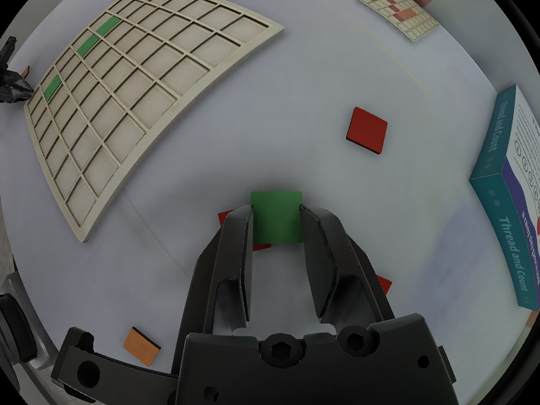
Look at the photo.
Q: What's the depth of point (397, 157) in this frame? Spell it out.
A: One hundred twenty-five millimetres.
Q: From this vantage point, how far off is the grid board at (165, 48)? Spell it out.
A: One hundred twenty-four millimetres.
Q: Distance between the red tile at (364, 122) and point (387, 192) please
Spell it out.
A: Forty-six millimetres.
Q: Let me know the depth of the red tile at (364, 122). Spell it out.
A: One hundred twenty-two millimetres.
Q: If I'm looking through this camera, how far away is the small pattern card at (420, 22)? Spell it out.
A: One hundred thirty-five millimetres.
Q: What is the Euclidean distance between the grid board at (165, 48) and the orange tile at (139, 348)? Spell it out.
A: Two hundred twenty-two millimetres.
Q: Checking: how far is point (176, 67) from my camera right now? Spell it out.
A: One hundred twenty-three millimetres.
